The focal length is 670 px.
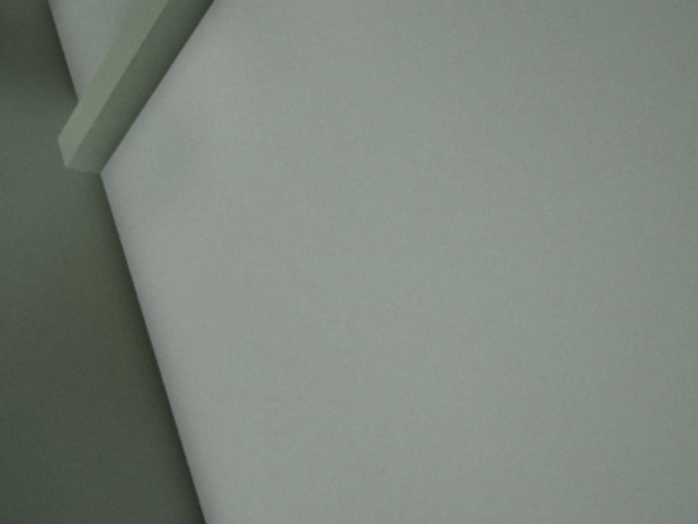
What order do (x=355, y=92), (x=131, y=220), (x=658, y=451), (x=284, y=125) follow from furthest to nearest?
(x=131, y=220) → (x=284, y=125) → (x=355, y=92) → (x=658, y=451)

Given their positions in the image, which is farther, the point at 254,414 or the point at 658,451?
the point at 254,414

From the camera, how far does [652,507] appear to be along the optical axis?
152mm

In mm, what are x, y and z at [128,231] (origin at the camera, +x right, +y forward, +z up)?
(-106, 325, 15)

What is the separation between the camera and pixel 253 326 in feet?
0.839

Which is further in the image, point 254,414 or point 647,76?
point 254,414

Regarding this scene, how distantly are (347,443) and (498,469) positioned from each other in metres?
0.056

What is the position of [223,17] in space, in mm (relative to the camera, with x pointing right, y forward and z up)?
(-53, 284, 103)

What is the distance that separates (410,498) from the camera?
0.199 m

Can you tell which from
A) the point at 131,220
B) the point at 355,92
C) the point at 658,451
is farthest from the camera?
the point at 131,220

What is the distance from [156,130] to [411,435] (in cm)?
19.4

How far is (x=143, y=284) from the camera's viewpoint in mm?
312

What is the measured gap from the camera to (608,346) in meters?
0.162

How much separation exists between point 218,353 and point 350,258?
80 millimetres

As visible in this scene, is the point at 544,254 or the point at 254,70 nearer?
the point at 544,254

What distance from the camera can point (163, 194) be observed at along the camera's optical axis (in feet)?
1.005

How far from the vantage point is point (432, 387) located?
0.197 m

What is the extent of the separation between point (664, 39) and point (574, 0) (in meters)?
0.028

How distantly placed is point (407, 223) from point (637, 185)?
71mm

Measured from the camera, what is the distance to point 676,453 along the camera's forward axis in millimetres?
149

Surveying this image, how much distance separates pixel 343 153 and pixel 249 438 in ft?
0.368

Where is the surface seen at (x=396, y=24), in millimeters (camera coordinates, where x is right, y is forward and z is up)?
(15, 217, 78)

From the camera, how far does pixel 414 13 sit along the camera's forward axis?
212 mm
